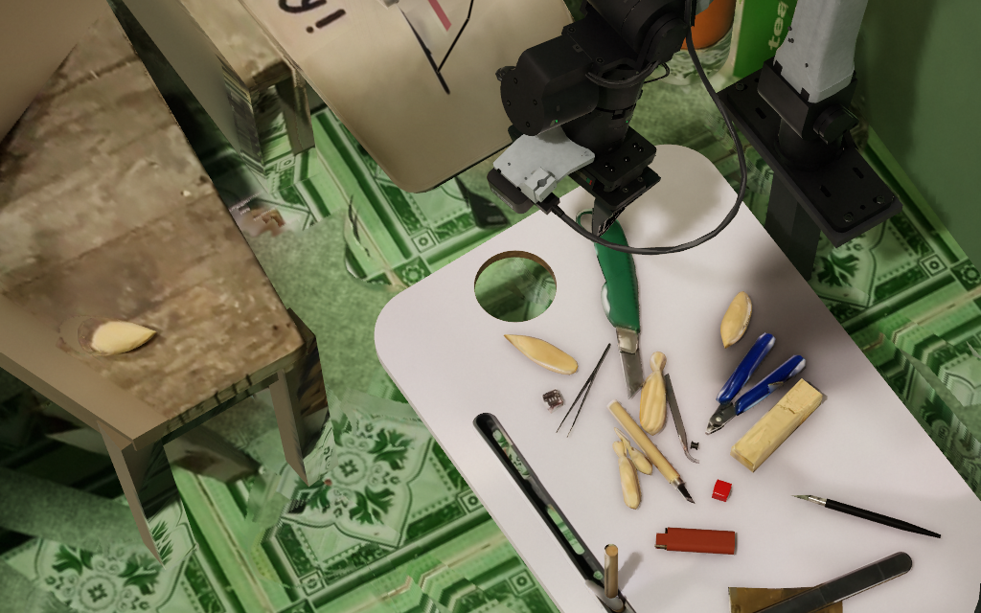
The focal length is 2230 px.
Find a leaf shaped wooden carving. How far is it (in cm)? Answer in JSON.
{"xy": [536, 351], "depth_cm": 211.9}
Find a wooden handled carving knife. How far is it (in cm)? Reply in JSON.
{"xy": [626, 422], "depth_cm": 207.9}
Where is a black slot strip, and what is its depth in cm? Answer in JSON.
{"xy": [548, 504], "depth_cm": 205.3}
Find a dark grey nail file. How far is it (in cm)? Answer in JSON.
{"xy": [886, 567], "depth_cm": 201.0}
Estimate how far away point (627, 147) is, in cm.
190.5
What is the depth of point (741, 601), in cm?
200.0
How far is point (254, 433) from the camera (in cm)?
237.5
